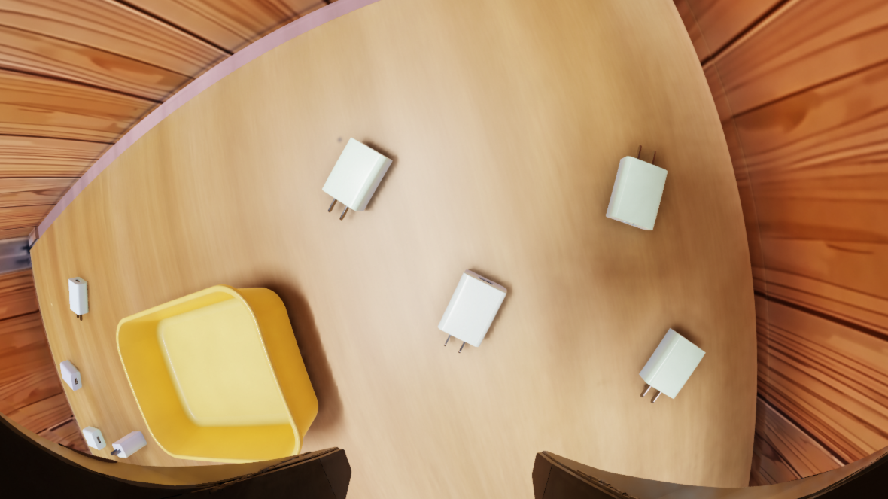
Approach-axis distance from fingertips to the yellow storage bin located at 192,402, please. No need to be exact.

Roughly 20 centimetres ahead of the tips.

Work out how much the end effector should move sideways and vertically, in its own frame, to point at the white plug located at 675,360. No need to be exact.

It's 18 centimetres right and 9 centimetres down in the gripper's frame.

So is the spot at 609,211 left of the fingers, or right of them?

Right, judging by the image.

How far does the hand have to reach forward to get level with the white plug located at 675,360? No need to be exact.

Roughly 15 centimetres ahead of the tips.

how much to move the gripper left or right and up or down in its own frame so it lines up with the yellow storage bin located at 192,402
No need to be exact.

Shift 32 centimetres left and 20 centimetres down.

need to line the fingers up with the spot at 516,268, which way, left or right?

For the spot at 516,268, it's right.

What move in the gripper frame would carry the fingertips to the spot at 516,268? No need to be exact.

The hand-frame displacement from the fingertips to the spot at 516,268 is 5 centimetres right, 3 centimetres down and 20 centimetres forward.

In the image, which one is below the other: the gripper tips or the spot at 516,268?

The gripper tips appear below the spot at 516,268 in the image.

